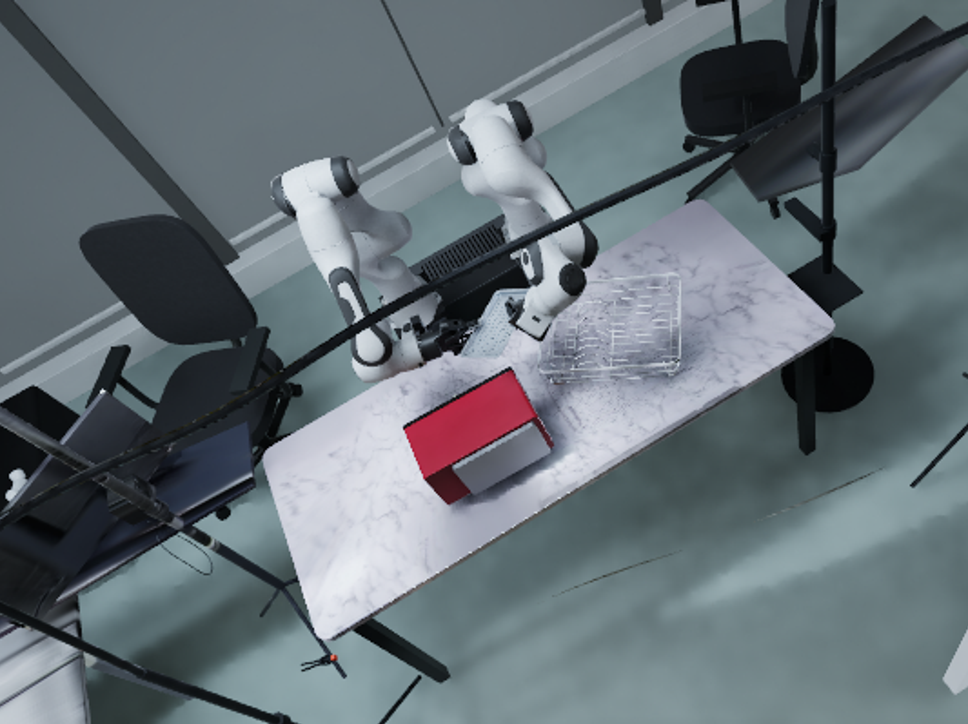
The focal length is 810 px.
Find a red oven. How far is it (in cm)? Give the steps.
Pixel: (460, 423)
Opposite edges: (419, 466), (532, 406)
Size in pixels = √((532 − 419)² + (466 − 406)²) = 128 px
True size ≈ 32.0 cm
Distance from the camera = focal length × true size / size in pixels = 810 × 32.0 / 128 = 202.5 cm
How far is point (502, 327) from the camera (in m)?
2.090
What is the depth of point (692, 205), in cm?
253.8
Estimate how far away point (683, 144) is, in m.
3.708
